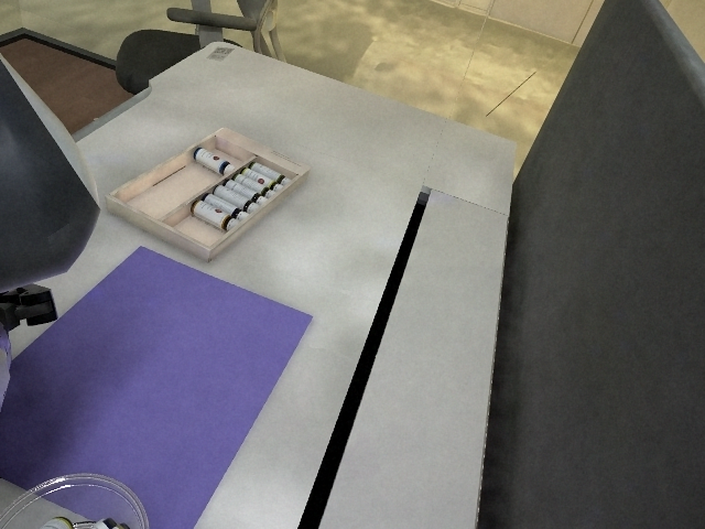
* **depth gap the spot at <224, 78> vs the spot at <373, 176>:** 15.9cm
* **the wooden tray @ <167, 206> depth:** 82.6cm
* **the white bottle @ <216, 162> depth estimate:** 90.2cm
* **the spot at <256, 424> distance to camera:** 59.4cm
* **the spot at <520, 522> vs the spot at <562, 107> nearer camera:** The spot at <520, 522>
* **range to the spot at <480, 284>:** 86.0cm
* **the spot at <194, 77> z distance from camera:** 115.9cm
